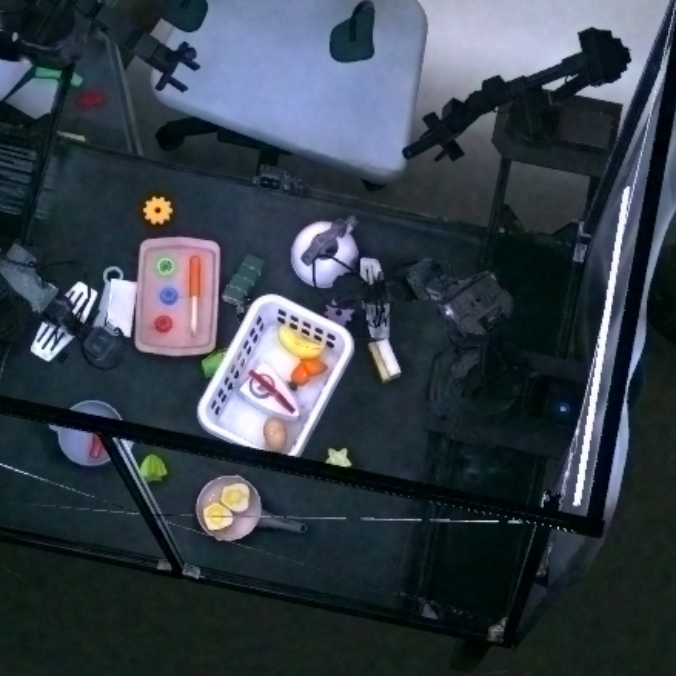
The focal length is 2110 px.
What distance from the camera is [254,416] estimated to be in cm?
386.2

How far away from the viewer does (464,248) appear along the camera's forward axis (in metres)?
3.946

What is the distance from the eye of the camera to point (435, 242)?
3949 millimetres

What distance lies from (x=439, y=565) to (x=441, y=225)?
641mm

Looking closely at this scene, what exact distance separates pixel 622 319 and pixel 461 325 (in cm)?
86.2

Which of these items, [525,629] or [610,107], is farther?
[610,107]

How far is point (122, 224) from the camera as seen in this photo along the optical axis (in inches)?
155.78

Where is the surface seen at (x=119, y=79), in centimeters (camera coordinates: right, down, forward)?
(-44.0, -52.1, 423.1)

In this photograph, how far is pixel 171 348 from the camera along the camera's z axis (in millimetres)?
3885

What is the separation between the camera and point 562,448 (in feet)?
12.557

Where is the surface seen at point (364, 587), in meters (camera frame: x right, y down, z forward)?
(0.047, 0.448, 3.792)

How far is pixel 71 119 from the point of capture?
13.701 ft

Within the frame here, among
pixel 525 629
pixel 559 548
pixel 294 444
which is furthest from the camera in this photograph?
pixel 294 444

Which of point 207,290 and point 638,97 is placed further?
point 207,290

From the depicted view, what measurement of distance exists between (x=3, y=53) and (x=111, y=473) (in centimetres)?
83.9

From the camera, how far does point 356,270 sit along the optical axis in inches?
151.43

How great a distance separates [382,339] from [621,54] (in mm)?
665
